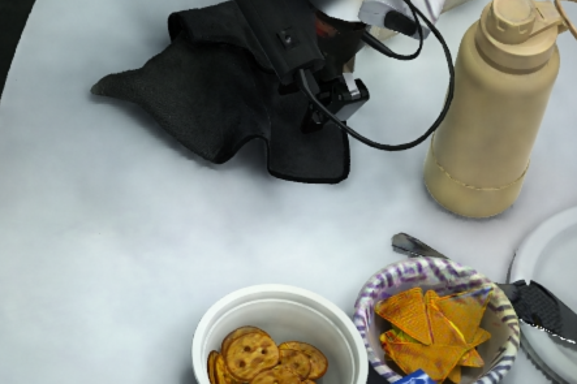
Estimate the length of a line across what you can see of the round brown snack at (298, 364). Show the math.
Physical size ≈ 3.1 cm
Edges: (280, 357), (311, 370)
Size in the image = √((311 - 280)² + (370 - 357)²) = 34 px
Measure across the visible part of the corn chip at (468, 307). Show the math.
Physical size ≈ 4.9 cm
Edges: (451, 322), (493, 287)
Size in the image = √((493 - 451)² + (322 - 287)²) = 55 px
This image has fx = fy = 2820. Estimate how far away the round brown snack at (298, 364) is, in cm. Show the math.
Distance from the camera = focal length · physical size / size in the image = 2820 · 3.1 / 34 = 257.1 cm
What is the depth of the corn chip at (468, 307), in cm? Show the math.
Distance from the camera = focal length · physical size / size in the image = 2820 · 4.9 / 55 = 251.2 cm
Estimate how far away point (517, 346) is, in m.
2.516
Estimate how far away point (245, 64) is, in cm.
267.2
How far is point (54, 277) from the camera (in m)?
2.554
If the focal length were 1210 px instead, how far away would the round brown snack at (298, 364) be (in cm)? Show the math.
Distance from the camera = focal length · physical size / size in the image = 1210 · 3.1 / 34 = 110.3 cm
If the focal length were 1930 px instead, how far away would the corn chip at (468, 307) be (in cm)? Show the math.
Distance from the camera = focal length · physical size / size in the image = 1930 · 4.9 / 55 = 171.9 cm
